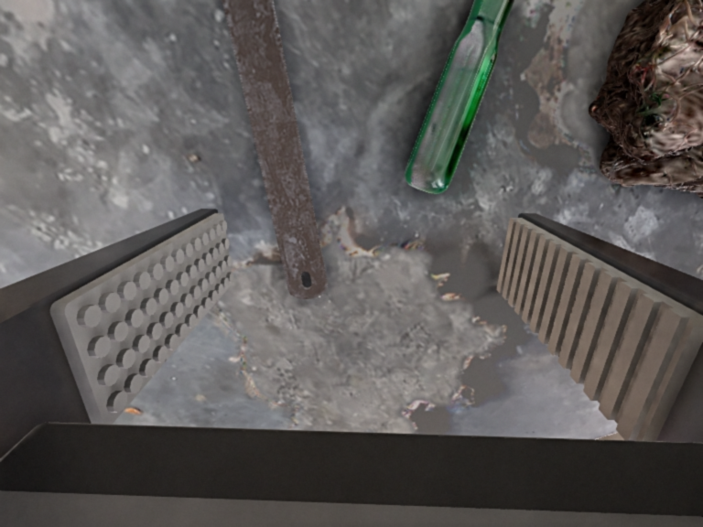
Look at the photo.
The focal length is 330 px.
| the flat metal bar at x=257, y=80 observed depth | 17.2 centimetres |
| measured depth of the green screwdriver at x=443, y=151 | 16.0 centimetres |
| depth to the point at x=470, y=355 | 22.5 centimetres |
| the point at x=7, y=33 observed depth | 16.8 centimetres |
| the point at x=528, y=413 distance from lens | 23.9 centimetres |
| the point at x=345, y=396 camera depth | 23.5 centimetres |
| depth at the point at x=85, y=46 | 17.0 centimetres |
| the point at x=659, y=116 camera depth | 14.7 centimetres |
